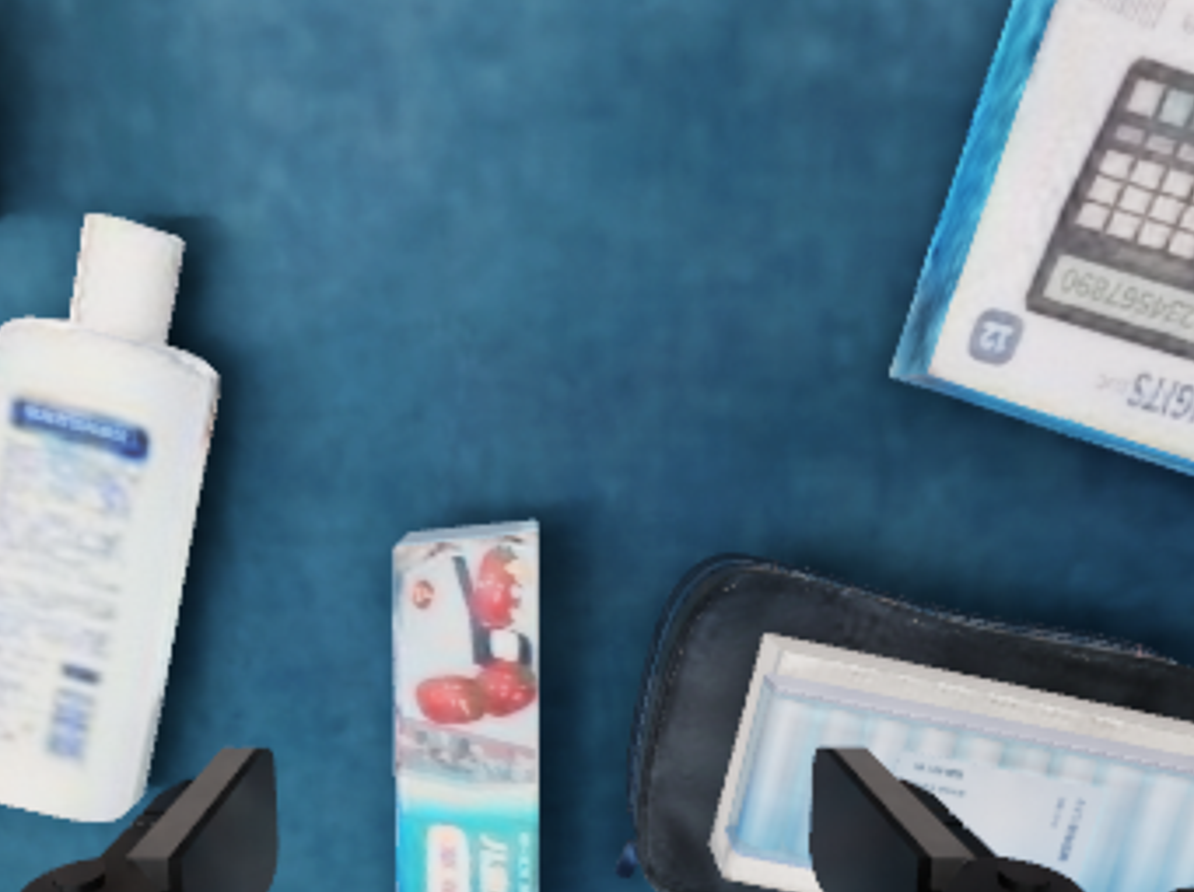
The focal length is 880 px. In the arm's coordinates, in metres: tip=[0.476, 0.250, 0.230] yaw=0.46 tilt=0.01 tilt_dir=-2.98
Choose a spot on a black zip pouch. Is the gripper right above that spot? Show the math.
Black zip pouch: pixel (670, 774)
Where the gripper would land: (537, 595)
Gap right in the picture: about 0.045 m
Gap up in the picture: about -0.062 m
Picture right, in the arm's axes = (cos(yaw), sin(yaw)) = (cos(0.46), sin(0.46)) = (0.896, 0.444)
Picture up, in the arm's axes = (-sin(yaw), cos(yaw)) = (-0.444, 0.896)
Move = gap right * picture right + gap up * picture up = 0.045 * (0.896, 0.444) + (-0.062) * (-0.444, 0.896) = (0.068, -0.036) m
Target = tip + move = (0.476, 0.250) + (0.068, -0.036) = (0.544, 0.214) m
Distance to move = sqrt(0.068^2 + (-0.036)^2) = 0.077 m
Lined up (within 0.02 m)? 0.077 >= 0.02, so no
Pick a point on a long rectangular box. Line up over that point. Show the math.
Long rectangular box: pixel (453, 757)
Where the gripper would land: (537, 595)
Gap right in the picture: about -0.029 m
Gap up in the picture: about -0.057 m
Picture right, in the arm's axes = (cos(yaw), sin(yaw)) = (cos(0.46), sin(0.46)) = (0.896, 0.444)
Picture up, in the arm's axes = (-sin(yaw), cos(yaw)) = (-0.444, 0.896)
Move = gap right * picture right + gap up * picture up = -0.029 * (0.896, 0.444) + (-0.057) * (-0.444, 0.896) = (-0.001, -0.064) m
Target = tip + move = (0.476, 0.250) + (-0.001, -0.064) = (0.475, 0.186) m
Distance to move = sqrt((-0.001)^2 + (-0.064)^2) = 0.064 m
Lined up before the move (within 0.02 m)? 0.064 >= 0.02, so no
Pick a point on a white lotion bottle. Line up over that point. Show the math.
White lotion bottle: pixel (75, 407)
Where the gripper would land: (537, 595)
Gap right in the picture: about -0.152 m
Gap up in the picture: about 0.063 m
Picture right, in the arm's axes = (cos(yaw), sin(yaw)) = (cos(0.46), sin(0.46)) = (0.896, 0.444)
Picture up, in the arm's axes = (-sin(yaw), cos(yaw)) = (-0.444, 0.896)
Move = gap right * picture right + gap up * picture up = -0.152 * (0.896, 0.444) + 0.063 * (-0.444, 0.896) = (-0.164, -0.011) m
Target = tip + move = (0.476, 0.250) + (-0.164, -0.011) = (0.312, 0.239) m
Distance to move = sqrt((-0.164)^2 + (-0.011)^2) = 0.164 m
Lined up before the move (within 0.02 m)? 0.164 >= 0.02, so no
